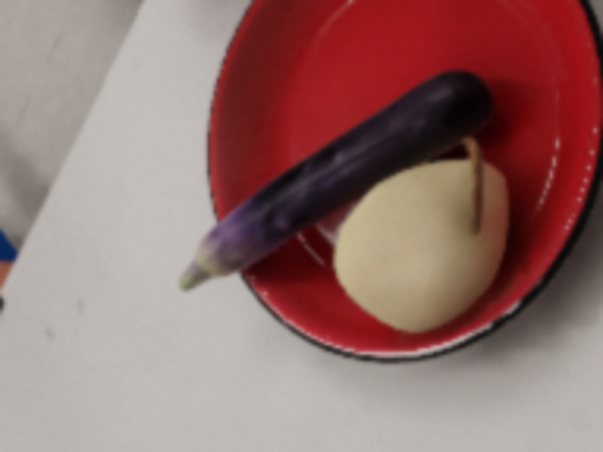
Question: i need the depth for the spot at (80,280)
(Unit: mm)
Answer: 663 millimeters

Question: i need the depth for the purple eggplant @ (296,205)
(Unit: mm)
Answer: 473 millimeters

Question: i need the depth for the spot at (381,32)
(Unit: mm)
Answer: 503 millimeters

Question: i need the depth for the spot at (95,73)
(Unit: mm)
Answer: 1541 millimeters

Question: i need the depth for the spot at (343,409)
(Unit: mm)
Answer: 509 millimeters

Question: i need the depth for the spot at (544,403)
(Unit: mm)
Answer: 439 millimeters

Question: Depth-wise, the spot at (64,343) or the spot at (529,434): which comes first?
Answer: the spot at (529,434)

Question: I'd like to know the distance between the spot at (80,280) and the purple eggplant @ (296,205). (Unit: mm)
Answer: 254 millimeters

